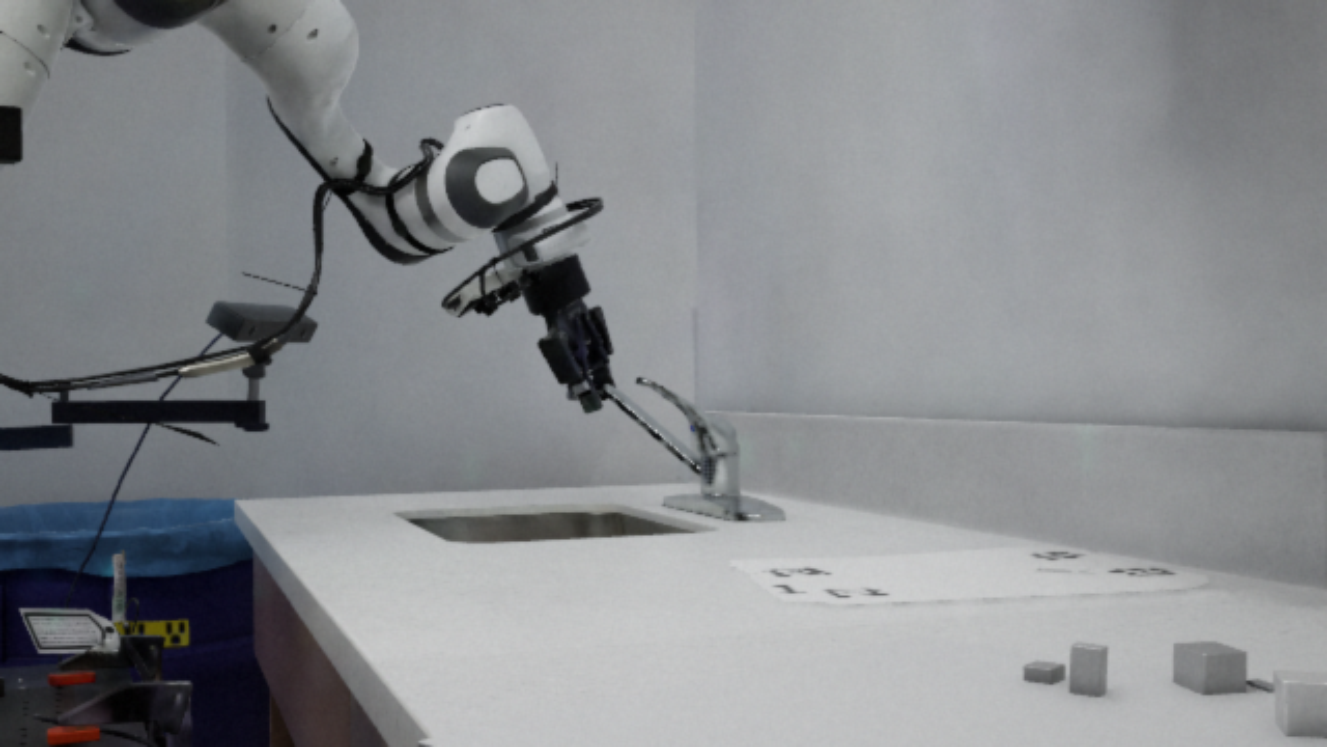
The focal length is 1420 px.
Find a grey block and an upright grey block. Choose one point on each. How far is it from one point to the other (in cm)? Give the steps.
Grey block: pixel (1213, 660), depth ≈ 58.2 cm
Upright grey block: pixel (1087, 671), depth ≈ 58.3 cm
Gap across the image ≈ 5.2 cm
Depth gap = 58.3 − 58.2 = 0.1 cm
Straight-line distance = √(gap across the image² + depth gap²) = √(5.2² + 0.1²) = 5.2 cm
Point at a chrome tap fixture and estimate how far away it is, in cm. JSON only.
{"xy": [706, 432], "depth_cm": 151.1}
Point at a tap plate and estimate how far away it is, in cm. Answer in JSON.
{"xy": [747, 509], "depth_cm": 143.8}
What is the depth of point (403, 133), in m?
2.224
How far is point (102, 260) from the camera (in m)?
2.306
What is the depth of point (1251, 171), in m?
1.004
